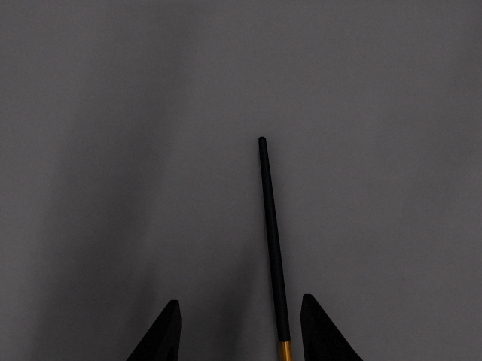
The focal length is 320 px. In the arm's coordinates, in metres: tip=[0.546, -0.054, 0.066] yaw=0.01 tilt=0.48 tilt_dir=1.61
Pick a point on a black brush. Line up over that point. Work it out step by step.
Black brush: at (271, 214)
Spot straight below the gripper: (242, 264)
Error right in the image ≈ 0.015 m
Error up in the image ≈ 0.029 m
Image right, in the arm's axes = (cos(yaw), sin(yaw)) = (cos(0.01), sin(0.01)) = (1.000, 0.010)
Image up, in the arm's axes = (-sin(yaw), cos(yaw)) = (-0.010, 1.000)
Move = error right × image right + error up × image up = 0.015 × (1.000, 0.010) + 0.029 × (-0.010, 1.000) = (0.015, 0.029) m
Target = tip + move = (0.546, -0.054) + (0.015, 0.029) = (0.561, -0.025) m
Length of the move = √(0.015² + 0.029²) = 0.033 m
Lined up before the move (within 0.02 m)? 0.033 ≥ 0.02, so no
